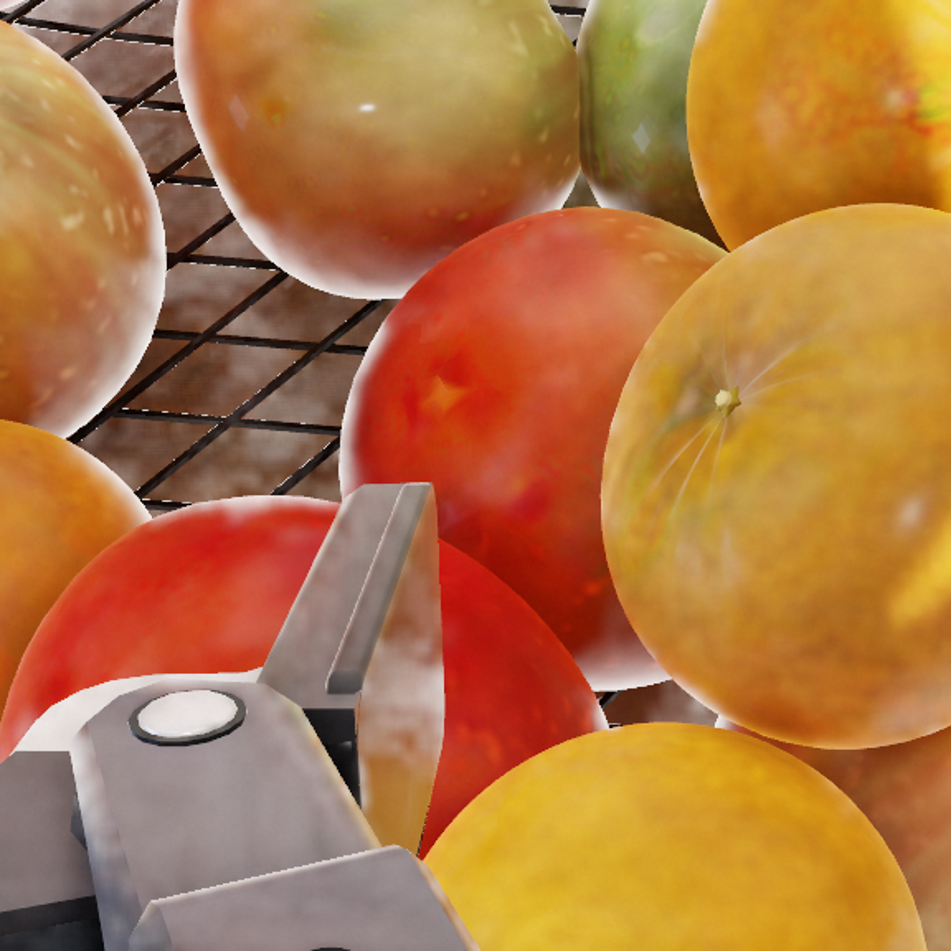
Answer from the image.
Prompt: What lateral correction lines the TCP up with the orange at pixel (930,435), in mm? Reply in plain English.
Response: Measured sideways from the fingers, the position of the orange at pixel (930,435) is 10 mm to the right.

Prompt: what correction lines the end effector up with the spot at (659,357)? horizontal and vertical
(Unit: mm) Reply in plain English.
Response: To center the spot at (659,357) on the tool axis, the gripper moves 13 mm to the left and 8 mm up.

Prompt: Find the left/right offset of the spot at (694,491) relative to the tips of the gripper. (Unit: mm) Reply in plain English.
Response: The left/right displacement of the spot at (694,491) relative to the tool tip is 10 mm to the left.

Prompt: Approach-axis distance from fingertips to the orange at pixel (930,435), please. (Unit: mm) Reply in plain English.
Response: The orange at pixel (930,435) lies ahead of the gripper tips, along the gripper axis, by 14 mm.

